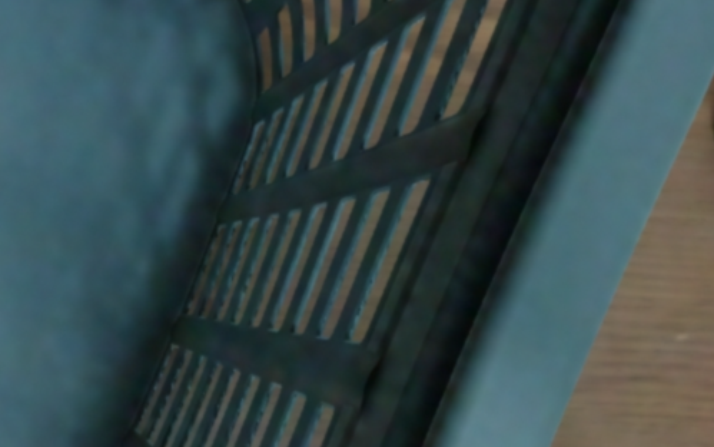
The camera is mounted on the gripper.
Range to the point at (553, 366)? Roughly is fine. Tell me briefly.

Close to 6 inches.

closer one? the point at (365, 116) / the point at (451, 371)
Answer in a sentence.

The point at (451, 371) is nearer the lens.

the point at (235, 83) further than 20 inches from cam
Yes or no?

no

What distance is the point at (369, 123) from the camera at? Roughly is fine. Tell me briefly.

Roughly 10 inches from the viewpoint.

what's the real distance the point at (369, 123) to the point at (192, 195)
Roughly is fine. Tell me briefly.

6 inches or so.

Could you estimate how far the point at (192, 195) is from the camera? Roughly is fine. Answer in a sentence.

I'd estimate 15 inches.

